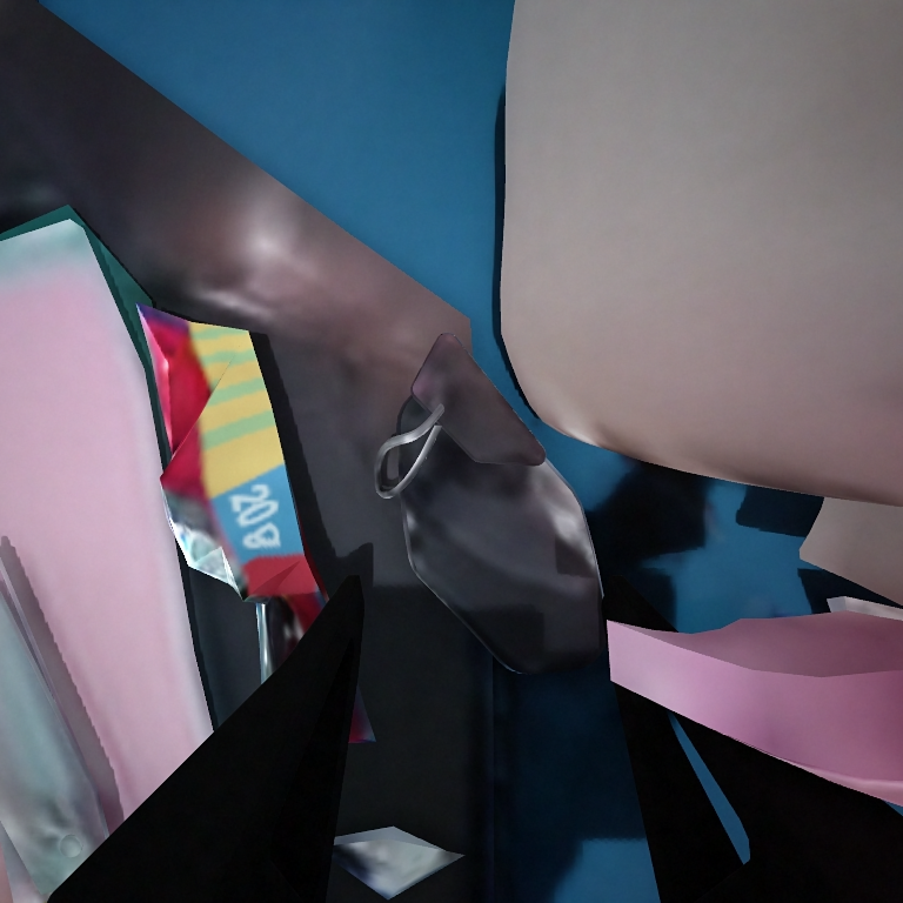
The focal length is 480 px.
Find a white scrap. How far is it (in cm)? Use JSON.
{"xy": [398, 856], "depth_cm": 13.4}
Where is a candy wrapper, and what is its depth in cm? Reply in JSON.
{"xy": [253, 502], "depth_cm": 12.8}
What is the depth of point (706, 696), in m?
0.071
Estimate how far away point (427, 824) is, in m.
0.142
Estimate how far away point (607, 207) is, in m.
0.064
